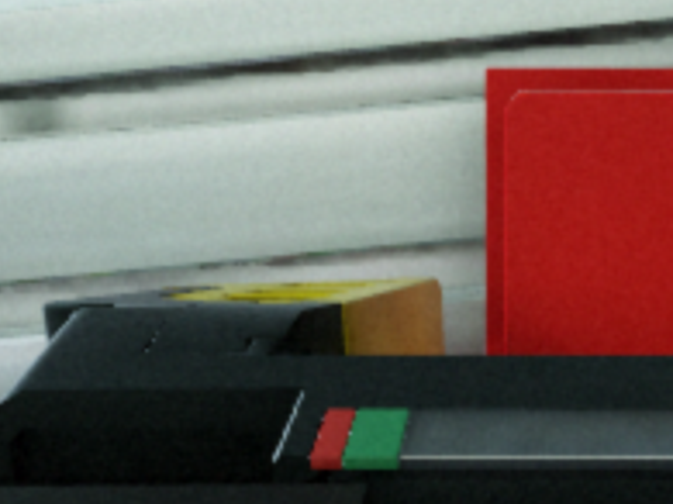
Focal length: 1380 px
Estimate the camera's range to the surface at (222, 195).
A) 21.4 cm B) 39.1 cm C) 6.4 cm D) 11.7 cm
A

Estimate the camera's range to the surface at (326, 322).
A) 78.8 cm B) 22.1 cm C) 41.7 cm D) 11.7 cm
D

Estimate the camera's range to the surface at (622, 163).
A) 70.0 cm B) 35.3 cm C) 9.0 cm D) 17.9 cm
D

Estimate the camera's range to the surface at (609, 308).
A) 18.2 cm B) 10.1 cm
A

